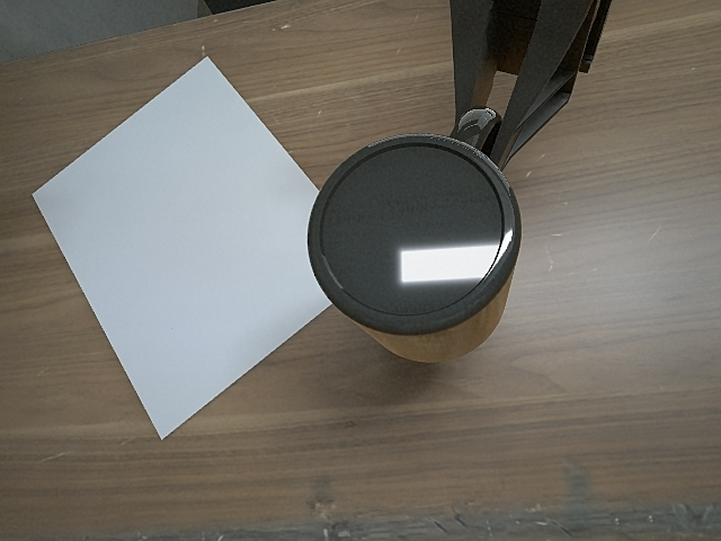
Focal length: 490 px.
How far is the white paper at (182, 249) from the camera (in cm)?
42.0
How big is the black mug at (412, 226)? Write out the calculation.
Actual size ≈ 11.6 cm
Endpoints: (395, 135), (438, 361)
Apparent size = √((438 − 395)² + (361 − 135)²) = 230 px
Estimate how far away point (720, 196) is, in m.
0.343
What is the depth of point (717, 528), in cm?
29.1
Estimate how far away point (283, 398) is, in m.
0.367
